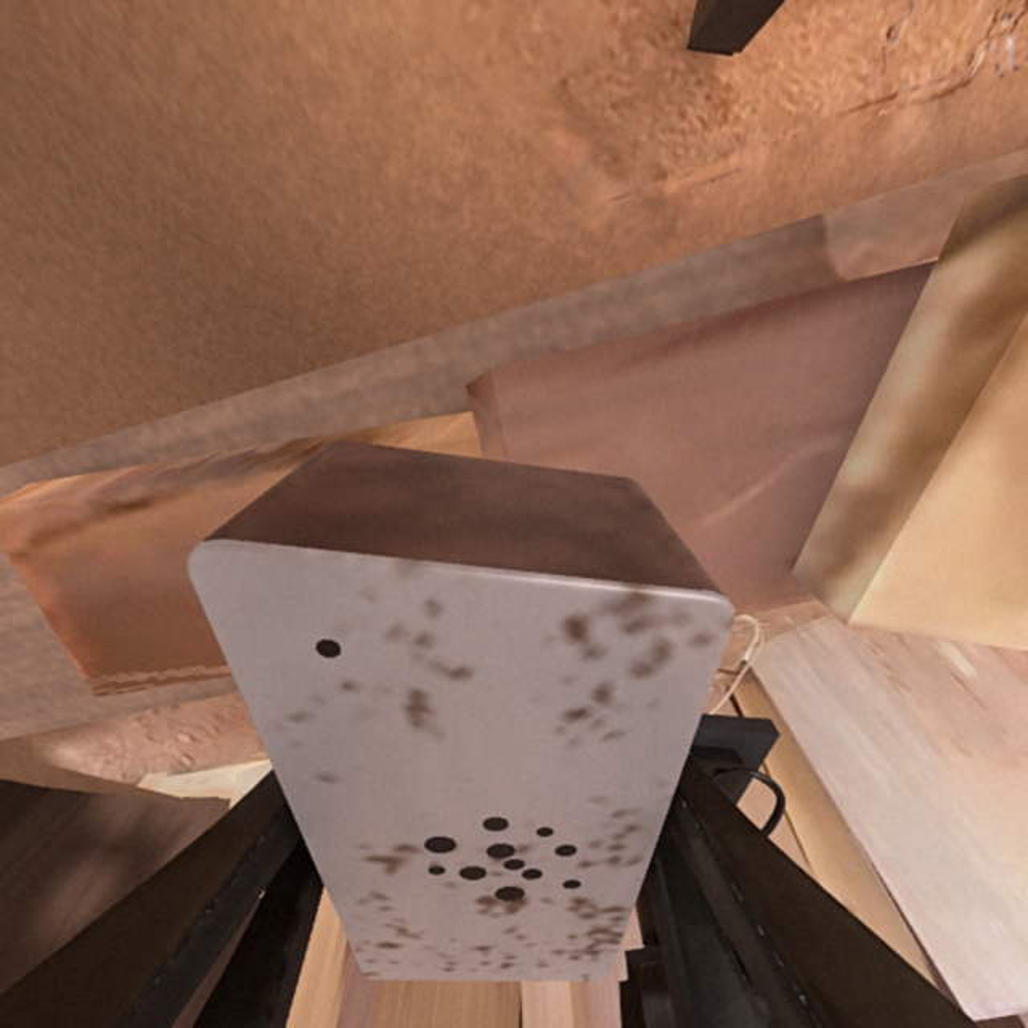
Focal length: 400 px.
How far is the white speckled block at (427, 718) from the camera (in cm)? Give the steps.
Real span ≈ 6.2 cm
Edge pixels: (241, 694), (688, 753)
Span in pixels = √((688 − 241)² + (753 − 694)²) = 451 px
Distance from the camera = focal length × real span ÷ span in pixels = 400 × 6.2 ÷ 451 = 5.5 cm
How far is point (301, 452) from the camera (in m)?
0.18
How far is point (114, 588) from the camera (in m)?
0.21
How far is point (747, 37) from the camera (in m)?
0.36
